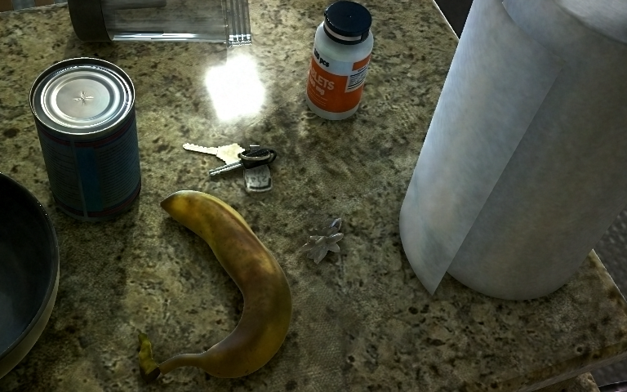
Seen from the camera, of the spot at (108, 126) and the spot at (399, 102) the further one is the spot at (399, 102).
Of the spot at (466, 127) and the spot at (128, 311), the one sitting further away is the spot at (128, 311).
The distance of the blue can @ (99, 153) from the spot at (108, 126) is about 2.4 cm.
The estimated distance from the spot at (466, 127) to the spot at (222, 212) is 21.7 cm.
Ranking the spot at (222, 212) and the spot at (338, 119) by depth, the farther comes out as the spot at (338, 119).
The distance separating the spot at (399, 102) and the spot at (128, 311) is roughly 32.4 cm.
